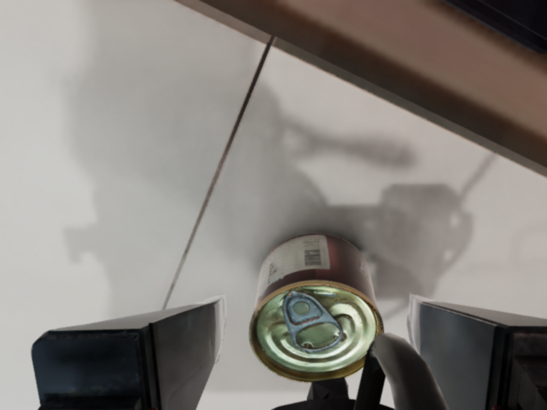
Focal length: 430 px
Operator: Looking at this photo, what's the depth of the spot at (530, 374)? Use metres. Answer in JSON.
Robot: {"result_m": 0.099}
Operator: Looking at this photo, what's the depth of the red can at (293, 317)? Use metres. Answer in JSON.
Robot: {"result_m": 0.173}
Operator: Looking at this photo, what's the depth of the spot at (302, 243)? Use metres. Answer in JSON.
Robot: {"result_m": 0.187}
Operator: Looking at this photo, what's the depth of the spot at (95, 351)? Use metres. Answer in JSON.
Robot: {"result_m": 0.114}
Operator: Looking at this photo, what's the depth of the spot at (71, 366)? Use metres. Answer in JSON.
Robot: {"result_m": 0.115}
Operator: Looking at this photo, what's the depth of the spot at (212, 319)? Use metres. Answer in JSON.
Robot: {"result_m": 0.165}
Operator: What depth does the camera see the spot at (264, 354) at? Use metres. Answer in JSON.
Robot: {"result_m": 0.184}
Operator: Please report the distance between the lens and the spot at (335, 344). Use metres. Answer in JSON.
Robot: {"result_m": 0.178}
